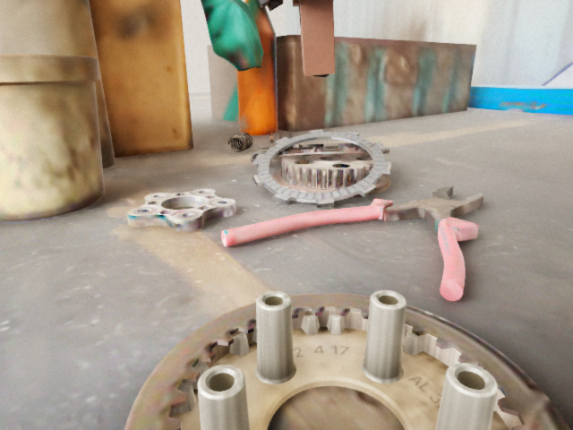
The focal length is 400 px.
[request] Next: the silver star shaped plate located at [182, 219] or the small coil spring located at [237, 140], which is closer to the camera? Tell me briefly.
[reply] Should be the silver star shaped plate.
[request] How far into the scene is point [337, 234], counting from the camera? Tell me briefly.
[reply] Point [337, 234] sits about 250 mm away.
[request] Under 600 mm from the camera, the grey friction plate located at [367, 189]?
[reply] Yes.
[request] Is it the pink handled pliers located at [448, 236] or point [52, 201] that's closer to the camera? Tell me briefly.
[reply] I'd say the pink handled pliers located at [448, 236].
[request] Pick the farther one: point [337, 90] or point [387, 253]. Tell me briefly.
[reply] Point [337, 90], by depth.
